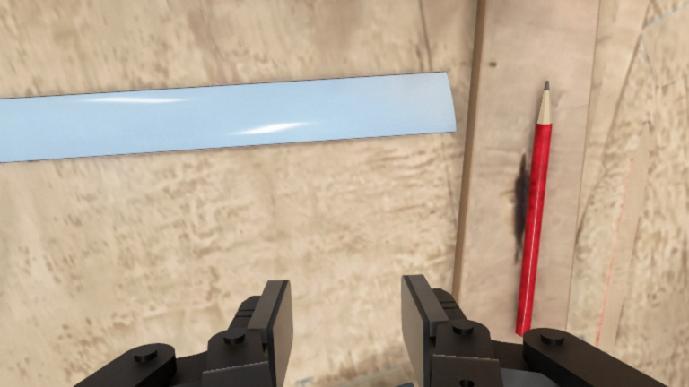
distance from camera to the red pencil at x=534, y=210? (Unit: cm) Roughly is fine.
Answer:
Looking through the camera, the red pencil at x=534, y=210 is about 28 cm away.
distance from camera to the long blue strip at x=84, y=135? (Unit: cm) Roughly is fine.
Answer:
Looking through the camera, the long blue strip at x=84, y=135 is about 28 cm away.
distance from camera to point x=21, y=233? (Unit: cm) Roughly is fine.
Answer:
Looking through the camera, point x=21, y=233 is about 31 cm away.
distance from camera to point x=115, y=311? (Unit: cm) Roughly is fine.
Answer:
Looking through the camera, point x=115, y=311 is about 32 cm away.
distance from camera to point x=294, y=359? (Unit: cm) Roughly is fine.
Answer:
Looking through the camera, point x=294, y=359 is about 34 cm away.
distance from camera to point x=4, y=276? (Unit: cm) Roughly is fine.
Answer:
Looking through the camera, point x=4, y=276 is about 31 cm away.
